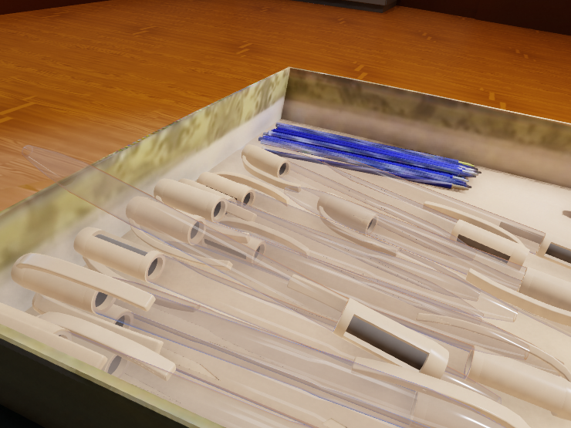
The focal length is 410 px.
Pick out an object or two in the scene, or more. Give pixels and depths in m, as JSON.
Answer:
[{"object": "empty pen barrel", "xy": [264, 348], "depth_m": 0.098}]

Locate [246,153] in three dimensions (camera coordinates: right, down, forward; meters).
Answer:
(-0.019, -0.030, 0.207)

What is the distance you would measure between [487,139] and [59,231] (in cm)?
20.6

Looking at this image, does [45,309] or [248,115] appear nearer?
[45,309]

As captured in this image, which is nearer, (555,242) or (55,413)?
(55,413)

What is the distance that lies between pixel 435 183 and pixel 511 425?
132mm

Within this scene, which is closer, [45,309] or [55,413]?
[55,413]

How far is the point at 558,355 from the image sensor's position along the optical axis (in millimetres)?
122

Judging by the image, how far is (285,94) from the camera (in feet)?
0.839

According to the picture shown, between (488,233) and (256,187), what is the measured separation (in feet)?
0.321

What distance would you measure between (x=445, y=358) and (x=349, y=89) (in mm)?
177

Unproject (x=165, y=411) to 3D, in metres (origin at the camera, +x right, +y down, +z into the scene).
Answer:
(-0.020, 0.033, 0.071)

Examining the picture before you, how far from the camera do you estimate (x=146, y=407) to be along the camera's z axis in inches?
2.83

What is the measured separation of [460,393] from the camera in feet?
0.307

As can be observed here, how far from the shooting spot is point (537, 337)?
128 mm

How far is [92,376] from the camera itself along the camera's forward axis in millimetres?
76

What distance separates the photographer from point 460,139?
8.87 inches

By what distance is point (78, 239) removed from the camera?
13.5 cm
